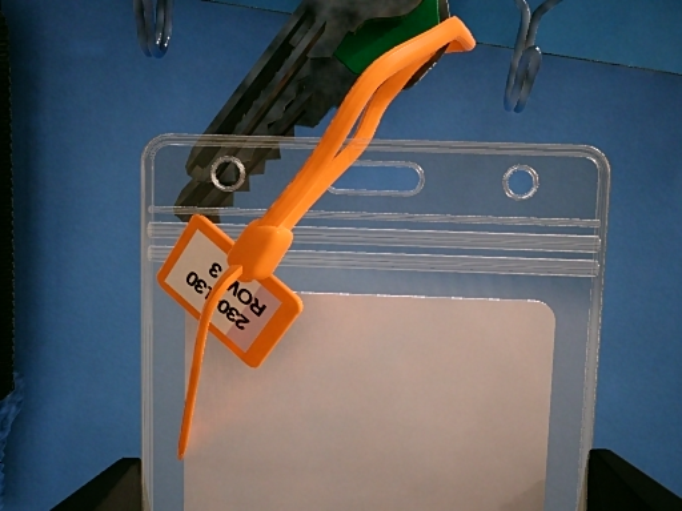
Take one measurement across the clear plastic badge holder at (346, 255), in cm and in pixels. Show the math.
Actual size ~ 6.7 cm
Edge pixels: (141, 255), (606, 255)
Size in pixels = 606 - 141 = 465 px
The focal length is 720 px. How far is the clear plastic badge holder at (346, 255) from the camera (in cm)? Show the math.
Depth = focal length * actual size / size in pixels = 720 * 6.7 / 465 = 10.4 cm
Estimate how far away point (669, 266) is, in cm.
19.0
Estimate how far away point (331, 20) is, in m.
0.105
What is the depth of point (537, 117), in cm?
18.1
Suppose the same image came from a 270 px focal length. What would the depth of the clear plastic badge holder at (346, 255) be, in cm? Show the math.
Depth = focal length * actual size / size in pixels = 270 * 6.7 / 465 = 3.9 cm
